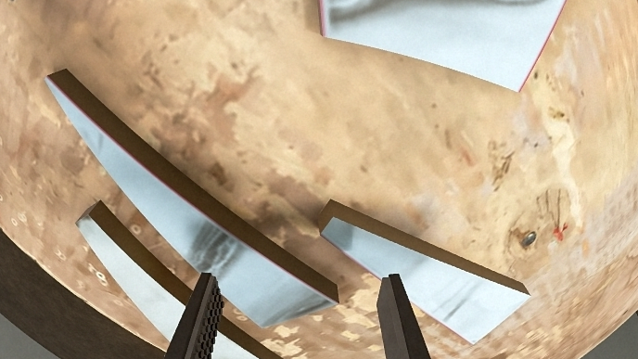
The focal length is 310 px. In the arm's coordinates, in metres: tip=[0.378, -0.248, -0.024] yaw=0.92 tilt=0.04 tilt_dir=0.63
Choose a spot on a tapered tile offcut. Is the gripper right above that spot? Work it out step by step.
Tapered tile offcut: pixel (451, 282)
Going straight down, the gripper lands at: (299, 221)
Error right in the image ≈ 0.101 m
Error up in the image ≈ -0.046 m
Image right, in the arm's axes = (cos(yaw), sin(yaw)) = (cos(0.92), sin(0.92)) = (0.606, 0.796)
Image up, in the arm's axes = (-sin(yaw), cos(yaw)) = (-0.796, 0.606)
Move = error right × image right + error up × image up = 0.101 × (0.606, 0.796) + (-0.046) × (-0.796, 0.606) = (0.098, 0.053) m
Target = tip + move = (0.378, -0.248) + (0.098, 0.053) = (0.476, -0.195) m
Length of the move = √(0.098² + 0.053²) = 0.111 m
Lined up (within 0.02 m)? 0.111 ≥ 0.02, so no
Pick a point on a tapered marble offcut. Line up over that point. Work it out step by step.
Tapered marble offcut: pixel (169, 204)
Going straight down, the gripper lands at: (299, 221)
Error right in the image ≈ -0.068 m
Error up in the image ≈ 0.023 m
Image right, in the arm's axes = (cos(yaw), sin(yaw)) = (cos(0.92), sin(0.92)) = (0.606, 0.796)
Image up, in the arm's axes = (-sin(yaw), cos(yaw)) = (-0.796, 0.606)
Move = error right × image right + error up × image up = -0.068 × (0.606, 0.796) + 0.023 × (-0.796, 0.606) = (-0.060, -0.040) m
Target = tip + move = (0.378, -0.248) + (-0.060, -0.040) = (0.318, -0.288) m
Length of the move = √((-0.060)² + (-0.040)²) = 0.072 m
Lined up before moving (within 0.02 m)? 0.072 ≥ 0.02, so no
